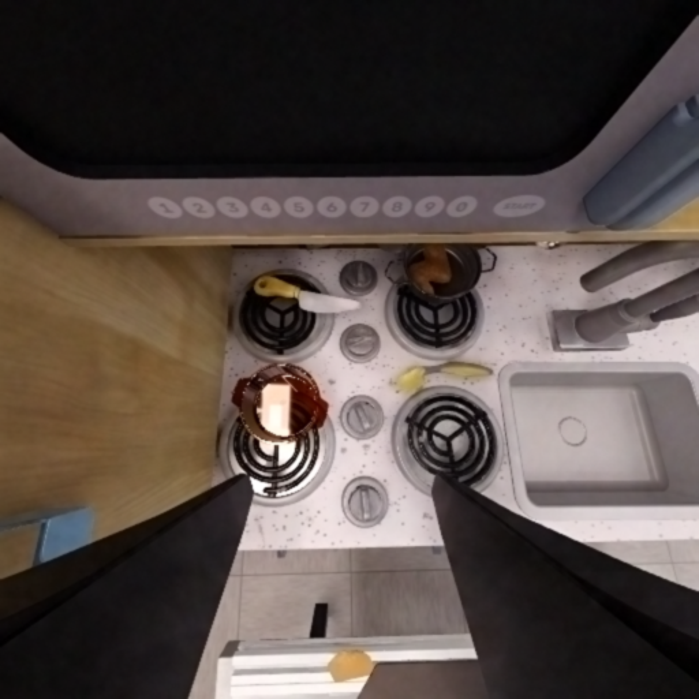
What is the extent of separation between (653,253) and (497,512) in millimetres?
292

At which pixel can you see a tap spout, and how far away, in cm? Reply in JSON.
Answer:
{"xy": [610, 275], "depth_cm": 27.0}

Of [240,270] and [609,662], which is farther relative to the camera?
[240,270]

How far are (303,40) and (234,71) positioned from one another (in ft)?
0.083

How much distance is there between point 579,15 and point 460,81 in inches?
1.30

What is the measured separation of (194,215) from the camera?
0.153 m

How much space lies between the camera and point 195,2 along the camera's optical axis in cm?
8.4

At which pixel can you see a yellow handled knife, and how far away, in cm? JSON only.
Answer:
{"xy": [275, 284], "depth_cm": 38.9}

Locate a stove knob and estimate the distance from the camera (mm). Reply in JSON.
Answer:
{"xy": [361, 414], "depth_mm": 358}

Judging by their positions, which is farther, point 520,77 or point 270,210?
point 270,210

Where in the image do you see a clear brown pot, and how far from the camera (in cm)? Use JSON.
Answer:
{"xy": [264, 397], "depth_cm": 36.2}

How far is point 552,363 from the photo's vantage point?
39.6 cm

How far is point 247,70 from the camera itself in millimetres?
99

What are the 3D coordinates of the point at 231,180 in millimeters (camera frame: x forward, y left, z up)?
(133, 52, 74)

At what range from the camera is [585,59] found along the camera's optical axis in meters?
0.098

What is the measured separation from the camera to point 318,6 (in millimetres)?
85

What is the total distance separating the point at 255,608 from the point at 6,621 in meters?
1.066

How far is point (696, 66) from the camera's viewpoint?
95 millimetres

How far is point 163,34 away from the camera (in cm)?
9.0

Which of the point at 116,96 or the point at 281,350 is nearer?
the point at 116,96

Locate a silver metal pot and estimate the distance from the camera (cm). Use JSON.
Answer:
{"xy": [463, 261], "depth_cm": 41.3}

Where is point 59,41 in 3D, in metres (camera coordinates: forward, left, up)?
(0.091, 0.087, 0.092)
